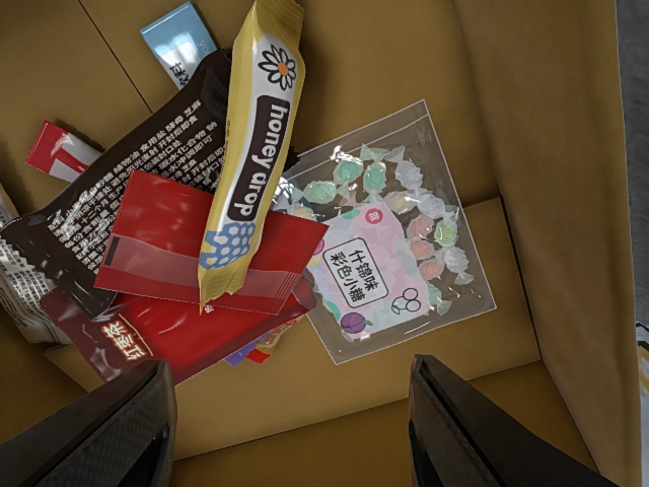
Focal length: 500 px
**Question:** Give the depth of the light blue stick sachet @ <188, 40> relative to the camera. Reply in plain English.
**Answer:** Somewhere near 188 mm.

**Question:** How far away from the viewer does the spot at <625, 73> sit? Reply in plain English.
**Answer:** Roughly 222 mm from the viewpoint.

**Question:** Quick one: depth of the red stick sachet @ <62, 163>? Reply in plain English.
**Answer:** Roughly 211 mm.

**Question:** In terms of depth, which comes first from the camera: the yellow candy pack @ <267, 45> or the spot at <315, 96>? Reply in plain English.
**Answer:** The yellow candy pack @ <267, 45>, I think.

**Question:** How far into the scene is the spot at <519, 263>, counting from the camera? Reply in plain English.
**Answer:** I'd estimate 251 mm.

